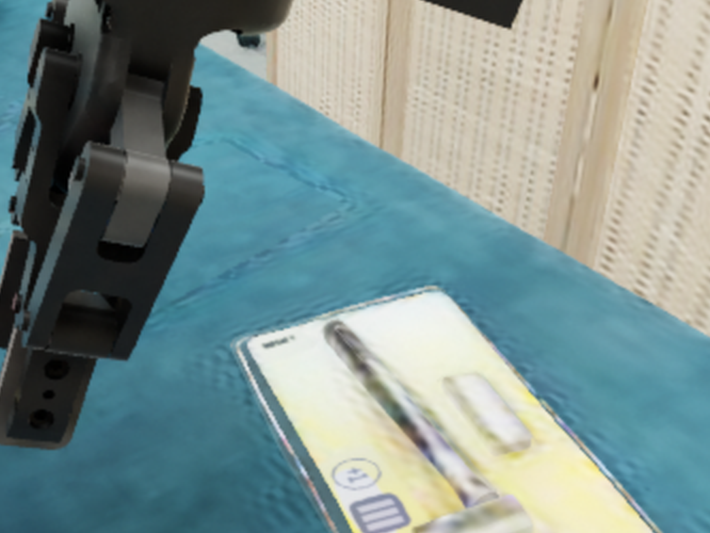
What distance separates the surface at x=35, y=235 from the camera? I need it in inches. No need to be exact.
10 inches
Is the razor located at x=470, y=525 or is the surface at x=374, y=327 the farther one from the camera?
the surface at x=374, y=327
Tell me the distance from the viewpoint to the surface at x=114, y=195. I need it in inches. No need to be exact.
8 inches
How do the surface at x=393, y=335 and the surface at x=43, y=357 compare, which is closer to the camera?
the surface at x=43, y=357
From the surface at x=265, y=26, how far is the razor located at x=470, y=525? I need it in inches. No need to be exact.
7 inches
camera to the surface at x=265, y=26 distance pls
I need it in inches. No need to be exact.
9 inches
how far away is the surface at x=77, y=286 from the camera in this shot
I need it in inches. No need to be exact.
9 inches
